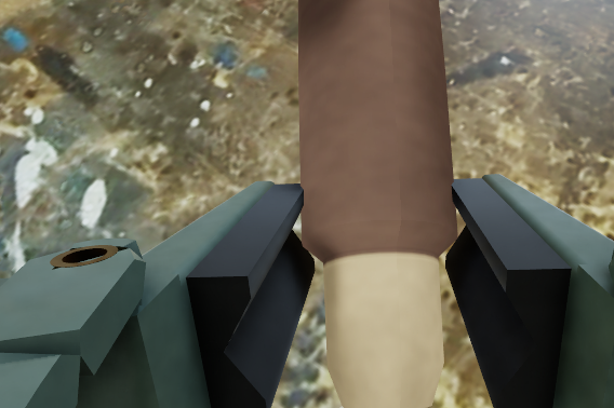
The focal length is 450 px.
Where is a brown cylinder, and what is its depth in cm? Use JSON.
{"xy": [390, 122], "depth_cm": 8.7}
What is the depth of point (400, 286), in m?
0.085
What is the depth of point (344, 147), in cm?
8.7
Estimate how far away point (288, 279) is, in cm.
8.7
